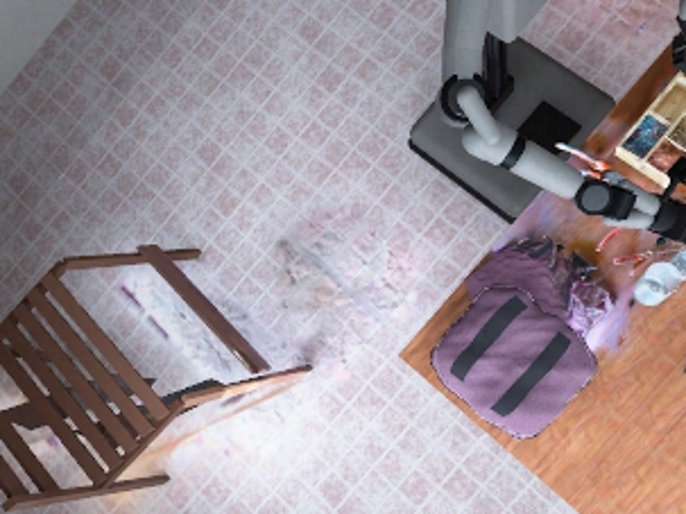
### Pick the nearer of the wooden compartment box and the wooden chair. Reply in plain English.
The wooden compartment box is nearer.

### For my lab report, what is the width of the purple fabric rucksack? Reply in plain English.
0.36 m or so.

